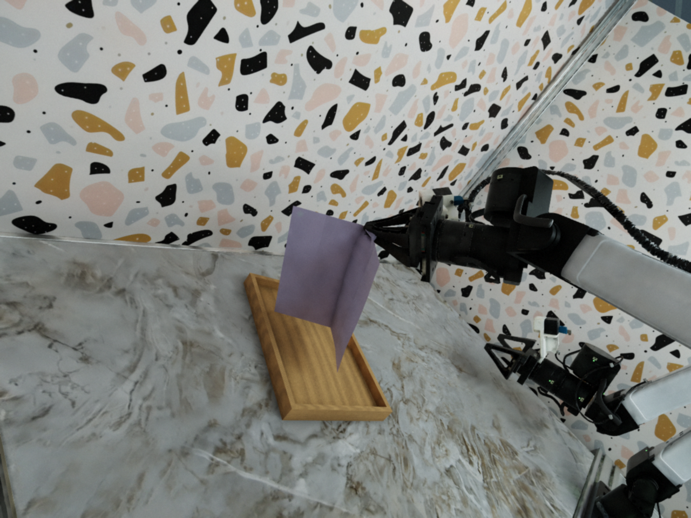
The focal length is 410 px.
> Which is at a greater distance from the camera, the wooden tray near (279, 372) or point (101, 12)?
The wooden tray near (279, 372)
> How far away does point (411, 373) sit from the point where this was shot?
816 mm
> Need depth of point (440, 76) from the camera.
864 mm
